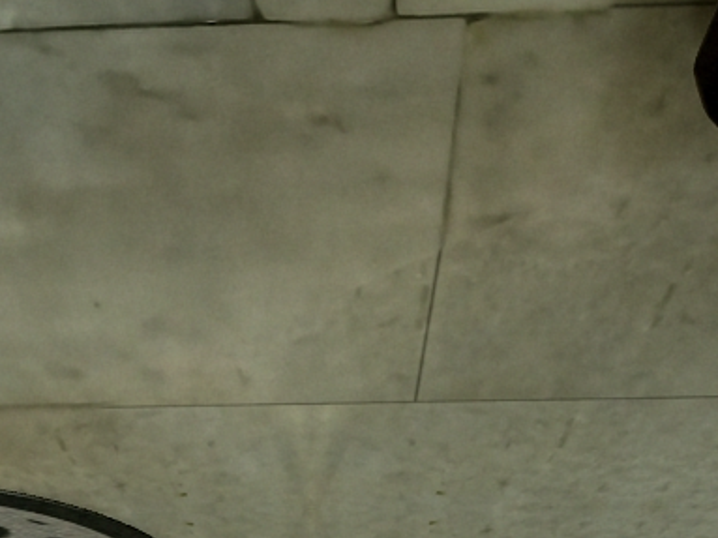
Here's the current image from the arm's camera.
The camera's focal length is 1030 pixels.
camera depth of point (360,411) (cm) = 104.0
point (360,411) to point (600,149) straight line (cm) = 40.1
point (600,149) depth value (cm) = 75.8
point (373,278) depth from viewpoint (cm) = 86.7
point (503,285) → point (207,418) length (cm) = 34.7
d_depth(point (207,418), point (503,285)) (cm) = 15.9
